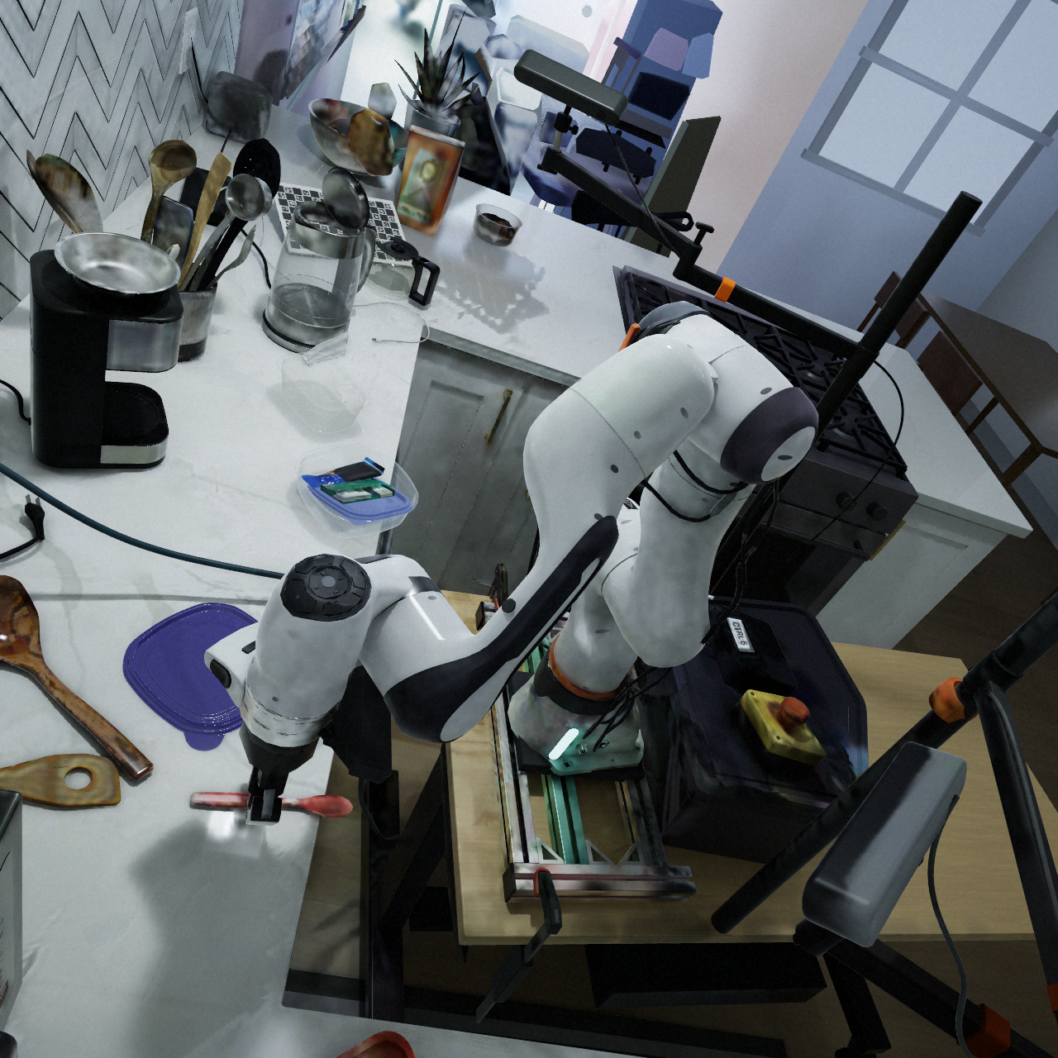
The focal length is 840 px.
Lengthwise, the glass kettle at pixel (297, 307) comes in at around 30.4 cm.
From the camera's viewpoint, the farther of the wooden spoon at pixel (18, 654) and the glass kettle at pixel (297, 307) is the glass kettle.
